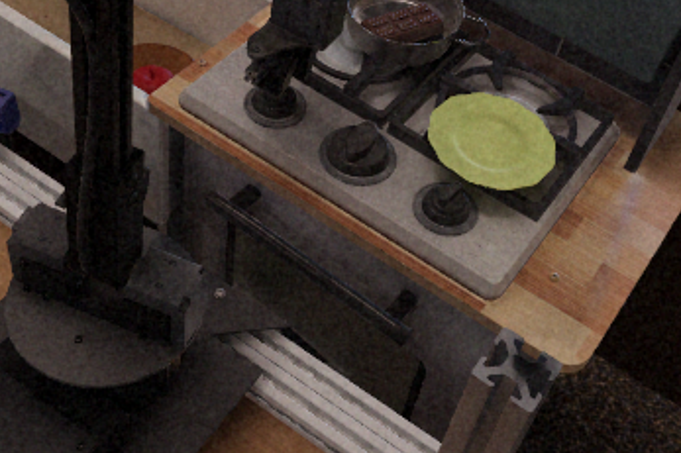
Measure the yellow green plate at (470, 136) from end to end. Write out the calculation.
Actual size ≈ 9.6 cm
Endpoints: (429, 127), (555, 156)
Size in pixels = sqrt((555 - 429)^2 + (156 - 127)^2) = 129 px
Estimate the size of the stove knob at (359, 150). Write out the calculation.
Actual size ≈ 4.8 cm
Endpoints: (327, 159), (388, 143)
Size in pixels = sqrt((388 - 327)^2 + (159 - 143)^2) = 63 px
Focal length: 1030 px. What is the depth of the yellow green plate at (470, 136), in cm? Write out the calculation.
Distance = focal length * actual size / size in pixels = 1030 * 9.6 / 129 = 76.7 cm
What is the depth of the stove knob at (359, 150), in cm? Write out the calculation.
Distance = focal length * actual size / size in pixels = 1030 * 4.8 / 63 = 78.5 cm
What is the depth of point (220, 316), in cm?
65.0
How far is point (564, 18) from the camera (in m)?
0.838
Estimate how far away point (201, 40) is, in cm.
99.6
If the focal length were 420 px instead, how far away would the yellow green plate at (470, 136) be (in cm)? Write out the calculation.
Distance = focal length * actual size / size in pixels = 420 * 9.6 / 129 = 31.3 cm
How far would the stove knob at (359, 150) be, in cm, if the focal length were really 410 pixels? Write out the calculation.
Distance = focal length * actual size / size in pixels = 410 * 4.8 / 63 = 31.2 cm
